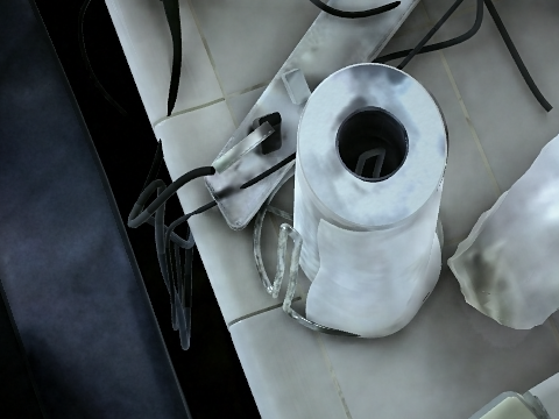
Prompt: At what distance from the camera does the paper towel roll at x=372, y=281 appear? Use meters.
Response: roughly 1.07 metres

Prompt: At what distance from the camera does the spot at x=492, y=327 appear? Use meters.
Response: roughly 1.22 metres

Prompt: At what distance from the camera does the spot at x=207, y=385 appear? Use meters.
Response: roughly 2.13 metres

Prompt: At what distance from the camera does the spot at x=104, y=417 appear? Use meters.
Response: roughly 1.50 metres

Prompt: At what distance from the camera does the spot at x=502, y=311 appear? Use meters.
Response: roughly 1.17 metres

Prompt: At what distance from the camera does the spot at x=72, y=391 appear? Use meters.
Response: roughly 1.51 metres

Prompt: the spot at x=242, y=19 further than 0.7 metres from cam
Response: yep

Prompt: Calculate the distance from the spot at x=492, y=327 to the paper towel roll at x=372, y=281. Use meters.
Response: roughly 0.18 metres

